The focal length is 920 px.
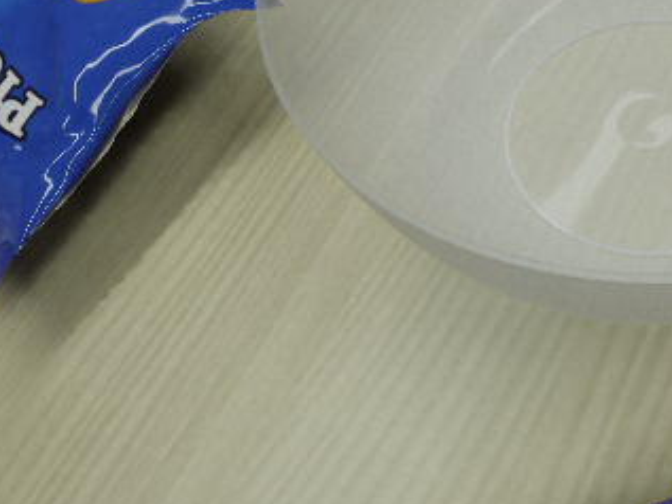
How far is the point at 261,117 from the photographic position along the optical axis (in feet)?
1.08

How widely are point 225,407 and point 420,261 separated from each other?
71mm

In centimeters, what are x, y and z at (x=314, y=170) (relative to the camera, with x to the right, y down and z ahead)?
(-0.7, -2.8, 31.2)

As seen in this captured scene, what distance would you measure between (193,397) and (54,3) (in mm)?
139

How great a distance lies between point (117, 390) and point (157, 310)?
27 mm

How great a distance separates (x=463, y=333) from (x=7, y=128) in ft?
0.52

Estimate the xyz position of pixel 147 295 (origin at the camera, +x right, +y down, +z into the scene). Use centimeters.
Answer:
(-5.9, 1.3, 30.6)

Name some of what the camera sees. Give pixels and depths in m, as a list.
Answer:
- blue snack bag (39, 60): 0.309 m

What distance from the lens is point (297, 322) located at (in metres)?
0.29

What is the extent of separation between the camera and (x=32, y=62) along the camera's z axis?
310mm

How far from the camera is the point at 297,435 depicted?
0.27 m

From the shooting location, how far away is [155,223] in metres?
0.32

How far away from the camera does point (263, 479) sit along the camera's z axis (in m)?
0.27

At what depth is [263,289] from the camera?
29.5cm

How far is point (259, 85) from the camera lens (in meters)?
0.34
